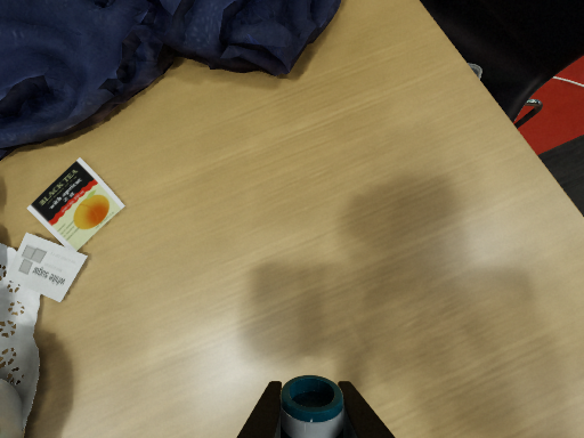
Input: Camera distance of the white paper doily at (25, 333)? Answer in mm.
Output: 197 millimetres
Input: Work out which of the spot at (507, 88) and the white sugar packet at (35, 264) is closer to the camera.
Output: the white sugar packet at (35, 264)
Input: The spot at (374, 329) and the spot at (358, 436): which one is nearer to the camera?
Output: the spot at (358, 436)
Input: Tell me how far into the scene the tea packet at (63, 216) sits, measured from the camera. Answer in mm.
Output: 217 millimetres
Input: Can you tell how far the spot at (138, 261) is from the camera? Answer in mm.
Output: 207 millimetres
Input: how far is the white sugar packet at (35, 264) from the spot at (138, 261) in real life
Answer in mm.
Output: 79 millimetres
Input: Checking: how far is the spot at (331, 104) from my camera right now? Answer in mm.
Output: 233 millimetres
